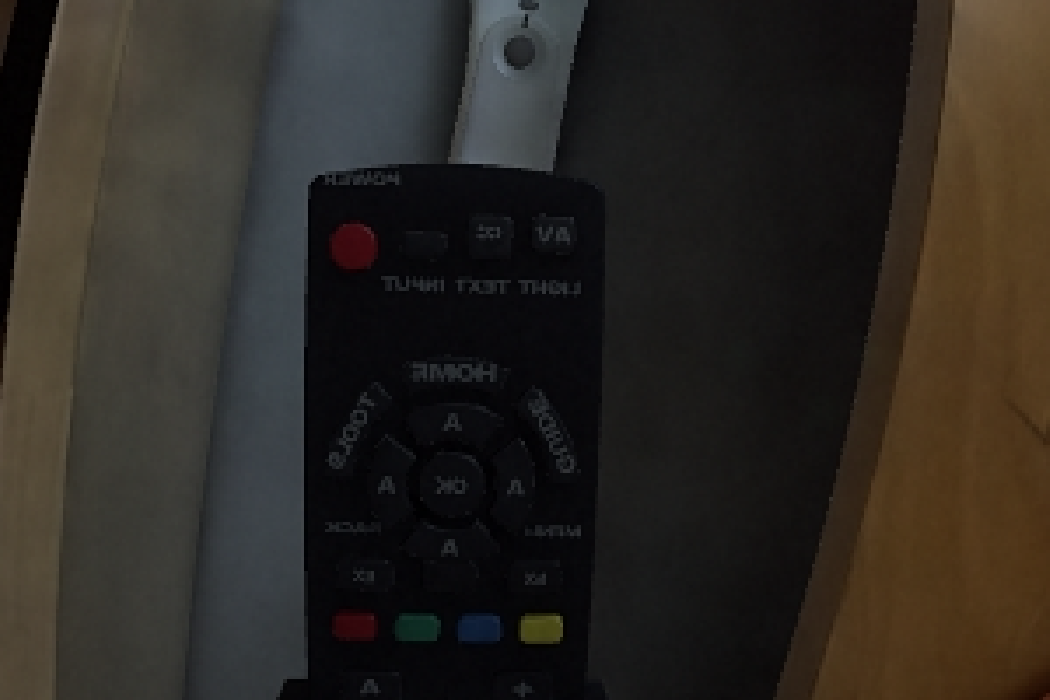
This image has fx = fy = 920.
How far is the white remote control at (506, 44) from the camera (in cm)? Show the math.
Actual size ≈ 4.7 cm
Edge pixels: (469, 41), (573, 52)
Size in pixels = √((573 - 469)² + (52 - 41)²) = 105 px
Distance from the camera = focal length × actual size / size in pixels = 920 × 4.7 / 105 = 41.2 cm
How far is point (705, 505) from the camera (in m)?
0.45
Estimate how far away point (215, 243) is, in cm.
40.0
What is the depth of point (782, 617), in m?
0.46
